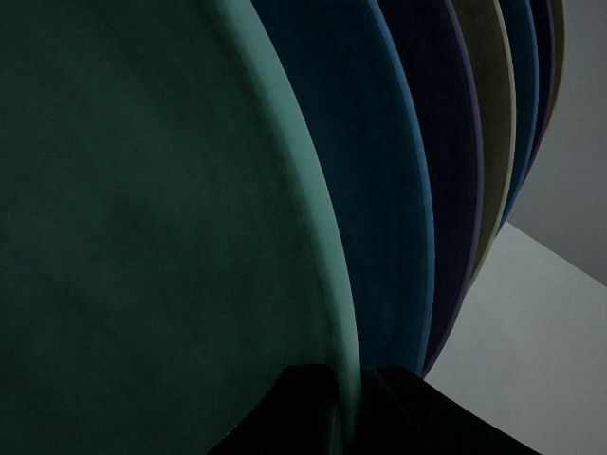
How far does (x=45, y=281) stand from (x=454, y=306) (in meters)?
0.09

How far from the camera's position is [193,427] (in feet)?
0.37

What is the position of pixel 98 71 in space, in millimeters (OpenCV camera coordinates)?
(-32, -24, 97)

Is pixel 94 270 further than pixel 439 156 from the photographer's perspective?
No

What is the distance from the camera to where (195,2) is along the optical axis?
0.08 m

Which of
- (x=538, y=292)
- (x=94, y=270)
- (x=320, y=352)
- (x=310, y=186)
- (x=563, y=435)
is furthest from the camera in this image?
(x=538, y=292)

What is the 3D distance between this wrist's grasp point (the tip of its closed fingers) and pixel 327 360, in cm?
0.9

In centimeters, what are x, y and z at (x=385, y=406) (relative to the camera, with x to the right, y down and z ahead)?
(0.8, 1.8, 6.2)

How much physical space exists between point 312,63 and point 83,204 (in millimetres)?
52

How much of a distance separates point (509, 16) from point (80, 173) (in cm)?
14.9

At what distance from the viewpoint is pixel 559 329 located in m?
0.43

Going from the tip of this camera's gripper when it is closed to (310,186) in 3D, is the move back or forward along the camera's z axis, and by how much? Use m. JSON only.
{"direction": "back", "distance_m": 0.024}

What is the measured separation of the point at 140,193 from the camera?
0.10 meters

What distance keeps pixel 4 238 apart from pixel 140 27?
0.05 m

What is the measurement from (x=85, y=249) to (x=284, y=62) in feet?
0.18

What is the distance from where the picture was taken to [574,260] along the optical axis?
1.690ft

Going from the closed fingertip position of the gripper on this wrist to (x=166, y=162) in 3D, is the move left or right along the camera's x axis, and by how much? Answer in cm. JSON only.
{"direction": "left", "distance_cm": 2.6}

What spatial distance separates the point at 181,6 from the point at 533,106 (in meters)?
0.14

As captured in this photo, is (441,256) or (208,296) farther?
(441,256)

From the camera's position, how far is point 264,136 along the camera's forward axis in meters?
0.08

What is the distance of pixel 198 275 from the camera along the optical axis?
101mm

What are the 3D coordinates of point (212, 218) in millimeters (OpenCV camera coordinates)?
(-14, -1, 96)

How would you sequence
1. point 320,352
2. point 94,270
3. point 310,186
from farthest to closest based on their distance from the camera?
1. point 94,270
2. point 320,352
3. point 310,186

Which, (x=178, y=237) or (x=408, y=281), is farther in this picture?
(x=408, y=281)

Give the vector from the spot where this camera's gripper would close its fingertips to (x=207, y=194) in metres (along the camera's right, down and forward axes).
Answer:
(-0.020, -0.032, 0.011)

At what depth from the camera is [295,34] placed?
124mm

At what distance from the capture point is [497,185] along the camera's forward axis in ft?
0.56
